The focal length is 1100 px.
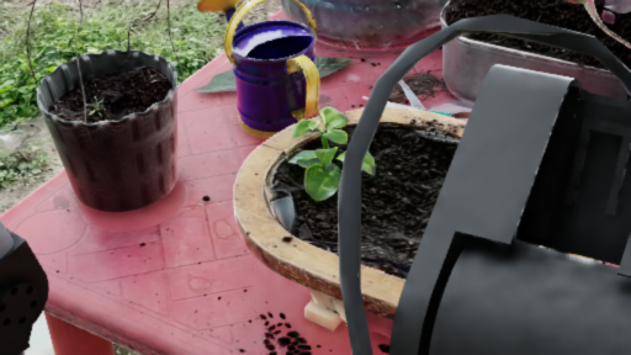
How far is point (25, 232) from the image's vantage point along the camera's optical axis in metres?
1.046

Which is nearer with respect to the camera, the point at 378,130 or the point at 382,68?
the point at 378,130

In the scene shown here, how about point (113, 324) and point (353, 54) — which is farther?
point (353, 54)

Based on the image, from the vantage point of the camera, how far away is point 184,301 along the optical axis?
0.950 metres

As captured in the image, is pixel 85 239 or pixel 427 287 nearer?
pixel 427 287

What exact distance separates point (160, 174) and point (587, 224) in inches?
27.69

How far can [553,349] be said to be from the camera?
0.338 metres

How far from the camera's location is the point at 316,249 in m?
0.845

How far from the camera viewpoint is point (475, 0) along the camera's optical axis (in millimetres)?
1163

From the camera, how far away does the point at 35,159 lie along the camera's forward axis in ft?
8.206

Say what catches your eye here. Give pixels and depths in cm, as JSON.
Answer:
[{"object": "large dark green leaf", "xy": [224, 79], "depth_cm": 125.3}, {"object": "black flower pot", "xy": [105, 105], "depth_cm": 106.2}, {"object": "green seedling", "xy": [317, 183], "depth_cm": 90.0}, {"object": "uprooted purple plant", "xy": [606, 30], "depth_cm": 100.3}]

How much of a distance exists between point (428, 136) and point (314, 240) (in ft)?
0.530

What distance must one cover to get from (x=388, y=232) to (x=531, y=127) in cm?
50.8

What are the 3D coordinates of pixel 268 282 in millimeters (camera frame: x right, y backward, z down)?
(-42, -963, 92)

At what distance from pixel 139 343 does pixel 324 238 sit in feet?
0.622

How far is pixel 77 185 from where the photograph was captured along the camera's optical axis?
1056 mm

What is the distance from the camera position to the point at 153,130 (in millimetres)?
1014

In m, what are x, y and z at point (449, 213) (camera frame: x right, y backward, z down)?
(0.045, -0.368, 0.012)
